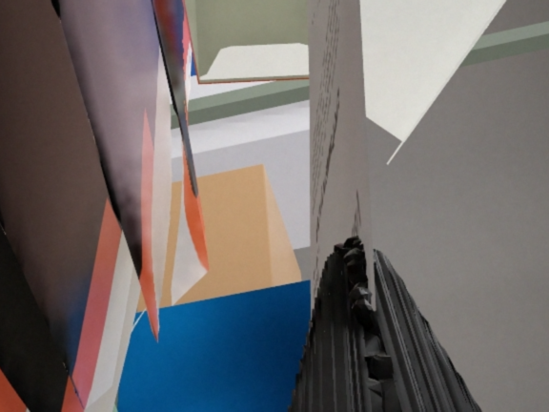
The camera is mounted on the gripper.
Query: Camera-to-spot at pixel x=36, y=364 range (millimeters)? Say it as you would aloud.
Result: Two hundred forty-three millimetres
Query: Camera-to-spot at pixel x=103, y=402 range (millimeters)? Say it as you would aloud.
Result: Three hundred eleven millimetres
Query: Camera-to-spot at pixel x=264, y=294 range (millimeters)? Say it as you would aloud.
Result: One thousand two hundred fourteen millimetres
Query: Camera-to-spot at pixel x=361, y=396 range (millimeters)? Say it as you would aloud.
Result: Seventy millimetres
